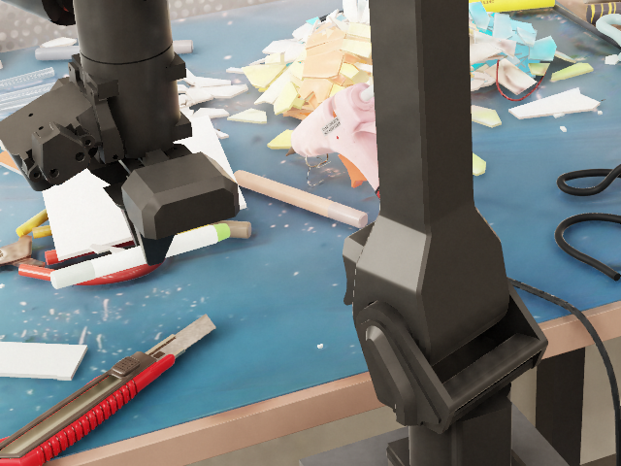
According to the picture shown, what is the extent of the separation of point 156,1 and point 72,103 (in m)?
0.08

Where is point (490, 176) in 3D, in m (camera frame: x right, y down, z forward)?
(0.137, -0.043, 1.282)

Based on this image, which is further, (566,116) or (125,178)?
(566,116)

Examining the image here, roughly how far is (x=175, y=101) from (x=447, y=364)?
0.25 meters

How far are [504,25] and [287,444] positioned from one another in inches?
26.69

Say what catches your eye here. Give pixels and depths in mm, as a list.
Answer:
- peach marker (261, 187): 1267 mm
- scissors (10, 252): 1203 mm
- red utility knife (40, 444): 1006 mm
- yellow-green scrap (555, 76): 1416 mm
- white marker (117, 258): 1097 mm

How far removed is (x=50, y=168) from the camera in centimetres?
99.8

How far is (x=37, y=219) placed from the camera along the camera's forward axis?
1.23 meters

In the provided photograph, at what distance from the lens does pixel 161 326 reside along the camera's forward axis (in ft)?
3.71

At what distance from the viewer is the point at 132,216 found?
100.7 cm

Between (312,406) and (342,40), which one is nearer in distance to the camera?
(312,406)

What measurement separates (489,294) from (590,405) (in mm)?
1224

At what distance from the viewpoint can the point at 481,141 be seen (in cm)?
133.0

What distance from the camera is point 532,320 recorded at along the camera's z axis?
92.7 cm

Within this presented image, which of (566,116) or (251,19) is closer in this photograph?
(566,116)

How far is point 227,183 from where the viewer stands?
1.00 metres

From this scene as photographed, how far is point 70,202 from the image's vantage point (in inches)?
48.38

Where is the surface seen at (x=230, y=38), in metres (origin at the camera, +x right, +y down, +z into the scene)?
(-0.072, -0.175, 1.518)
